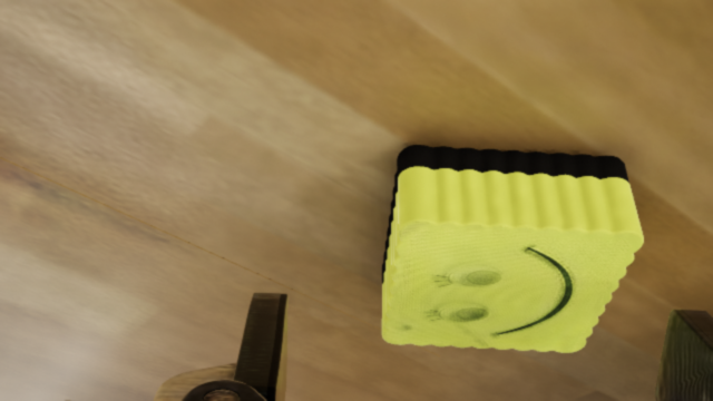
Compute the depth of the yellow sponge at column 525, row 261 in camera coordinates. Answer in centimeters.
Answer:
16.6 cm
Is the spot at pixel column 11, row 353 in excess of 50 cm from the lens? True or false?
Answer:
False
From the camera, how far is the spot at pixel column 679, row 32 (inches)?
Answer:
5.8 in
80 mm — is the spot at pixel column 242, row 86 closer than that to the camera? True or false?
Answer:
False
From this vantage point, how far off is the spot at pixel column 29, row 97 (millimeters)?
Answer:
163 mm
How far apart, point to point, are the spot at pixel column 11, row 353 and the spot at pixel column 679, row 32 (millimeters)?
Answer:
215 mm
